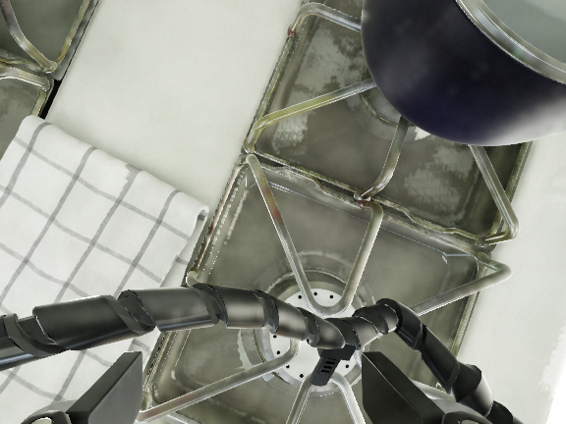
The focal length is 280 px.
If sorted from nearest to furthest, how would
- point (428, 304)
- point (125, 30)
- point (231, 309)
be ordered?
1. point (231, 309)
2. point (428, 304)
3. point (125, 30)

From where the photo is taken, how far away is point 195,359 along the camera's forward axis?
23.6cm

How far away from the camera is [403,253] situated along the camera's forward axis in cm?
26.4

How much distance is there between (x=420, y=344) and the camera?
0.339 ft

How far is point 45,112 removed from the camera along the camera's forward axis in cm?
21.5

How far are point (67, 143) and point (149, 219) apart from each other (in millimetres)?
86

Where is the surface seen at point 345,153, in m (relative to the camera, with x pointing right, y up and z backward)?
(0.054, 0.053, -0.264)

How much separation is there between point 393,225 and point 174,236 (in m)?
0.182

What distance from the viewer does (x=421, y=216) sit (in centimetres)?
26.7

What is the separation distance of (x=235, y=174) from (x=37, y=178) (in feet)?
0.511

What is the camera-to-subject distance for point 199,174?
0.738ft

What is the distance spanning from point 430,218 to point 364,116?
0.359ft

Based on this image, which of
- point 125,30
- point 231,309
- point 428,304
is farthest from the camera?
point 125,30

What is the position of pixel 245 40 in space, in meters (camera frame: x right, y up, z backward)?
(-0.034, 0.147, -0.237)

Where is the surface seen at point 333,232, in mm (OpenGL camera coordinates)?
(43, -18, -258)

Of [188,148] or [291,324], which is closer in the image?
[291,324]

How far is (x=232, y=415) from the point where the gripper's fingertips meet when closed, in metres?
0.158

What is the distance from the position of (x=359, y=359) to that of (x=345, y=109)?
20.5 cm

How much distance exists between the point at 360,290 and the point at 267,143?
152mm

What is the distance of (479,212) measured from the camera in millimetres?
266

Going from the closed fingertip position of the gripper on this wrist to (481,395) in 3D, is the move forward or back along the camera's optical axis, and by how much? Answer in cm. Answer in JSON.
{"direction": "back", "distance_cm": 2.8}

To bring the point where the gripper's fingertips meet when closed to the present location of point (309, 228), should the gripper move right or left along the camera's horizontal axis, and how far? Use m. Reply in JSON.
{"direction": "right", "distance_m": 0.036}

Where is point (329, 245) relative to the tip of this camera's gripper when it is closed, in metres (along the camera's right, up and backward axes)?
(0.054, 0.035, -0.136)

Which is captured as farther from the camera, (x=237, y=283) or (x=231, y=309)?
(x=237, y=283)

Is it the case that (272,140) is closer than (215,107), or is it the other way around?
(215,107)

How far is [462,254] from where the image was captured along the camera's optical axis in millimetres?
255

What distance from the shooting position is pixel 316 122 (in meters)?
0.262
